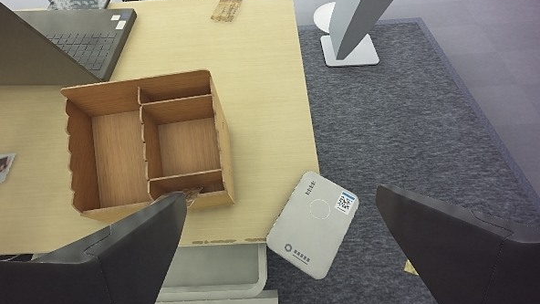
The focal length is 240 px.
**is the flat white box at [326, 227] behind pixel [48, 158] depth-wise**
No

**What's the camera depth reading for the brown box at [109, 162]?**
Around 332mm

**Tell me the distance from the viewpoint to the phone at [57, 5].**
Around 571mm

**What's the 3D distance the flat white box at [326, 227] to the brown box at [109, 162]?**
Around 316mm

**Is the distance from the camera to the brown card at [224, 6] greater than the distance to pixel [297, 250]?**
Yes

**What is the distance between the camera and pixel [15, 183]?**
Around 375mm

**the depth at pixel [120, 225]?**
Around 70mm

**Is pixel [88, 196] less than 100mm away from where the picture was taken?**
No

